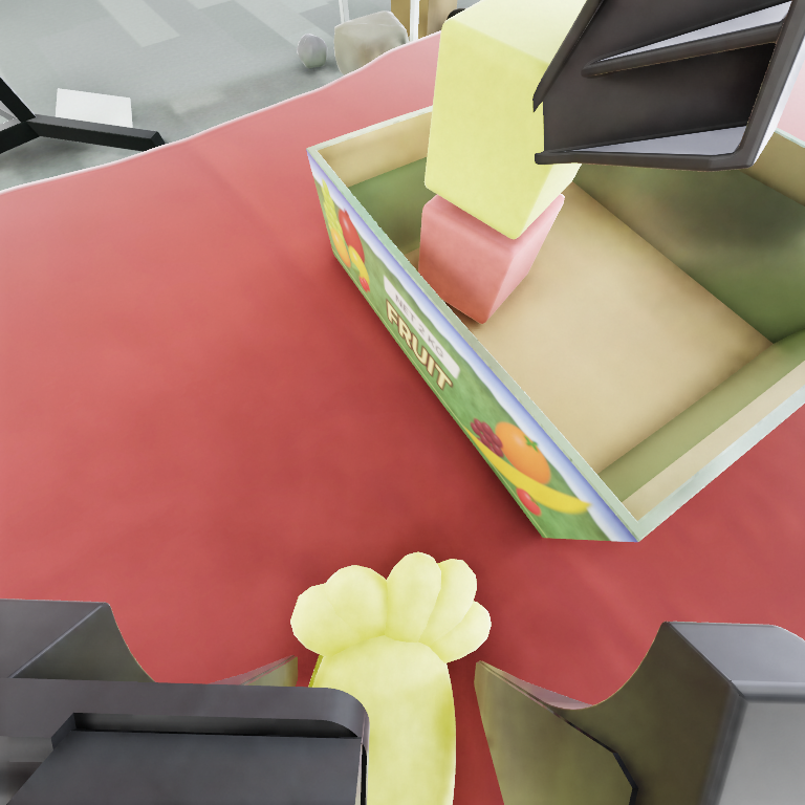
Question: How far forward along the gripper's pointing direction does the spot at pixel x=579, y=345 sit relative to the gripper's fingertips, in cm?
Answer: ~10.5 cm

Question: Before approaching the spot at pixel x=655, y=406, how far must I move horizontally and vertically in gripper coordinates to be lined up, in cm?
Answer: 16.7 cm to the right and 9.7 cm up

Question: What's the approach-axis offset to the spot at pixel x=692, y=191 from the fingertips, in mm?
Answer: ~137 mm

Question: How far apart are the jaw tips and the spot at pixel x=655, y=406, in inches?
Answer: ~8.2 in

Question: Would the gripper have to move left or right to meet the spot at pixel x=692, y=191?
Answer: Right

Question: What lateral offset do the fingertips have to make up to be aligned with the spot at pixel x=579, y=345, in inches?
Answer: 5.0 in to the right

